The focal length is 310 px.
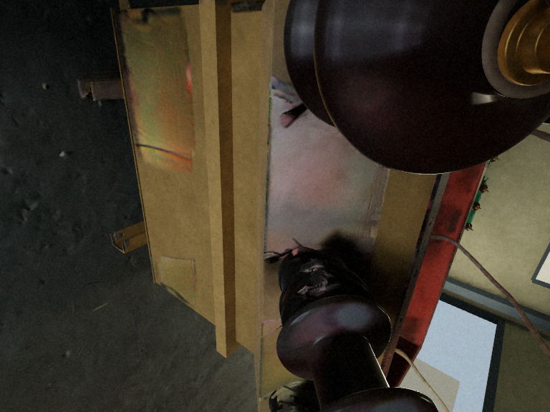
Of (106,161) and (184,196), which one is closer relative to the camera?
(184,196)

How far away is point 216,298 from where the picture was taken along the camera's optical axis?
2.449ft

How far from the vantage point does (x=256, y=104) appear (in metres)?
0.53

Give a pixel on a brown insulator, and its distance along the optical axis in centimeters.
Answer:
(342, 343), 33.1 centimeters

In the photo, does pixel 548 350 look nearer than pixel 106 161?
Yes

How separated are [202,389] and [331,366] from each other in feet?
5.00

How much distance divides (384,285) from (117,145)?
0.76 m

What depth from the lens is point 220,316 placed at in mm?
763

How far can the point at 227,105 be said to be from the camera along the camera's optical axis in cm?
55.3

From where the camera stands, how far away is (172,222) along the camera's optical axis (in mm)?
825

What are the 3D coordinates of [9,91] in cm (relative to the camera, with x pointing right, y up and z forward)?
(-54.9, 23.6, 64.6)

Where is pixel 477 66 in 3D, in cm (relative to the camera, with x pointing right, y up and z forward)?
(7.1, 4.9, 10.9)

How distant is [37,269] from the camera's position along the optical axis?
79.0cm

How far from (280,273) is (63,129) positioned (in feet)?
2.11

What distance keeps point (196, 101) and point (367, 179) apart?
37.8cm

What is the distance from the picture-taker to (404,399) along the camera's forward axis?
0.835ft

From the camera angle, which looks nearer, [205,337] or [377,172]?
[377,172]

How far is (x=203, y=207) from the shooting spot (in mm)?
720

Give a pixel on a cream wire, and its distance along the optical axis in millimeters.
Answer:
[400, 352], 572 millimeters
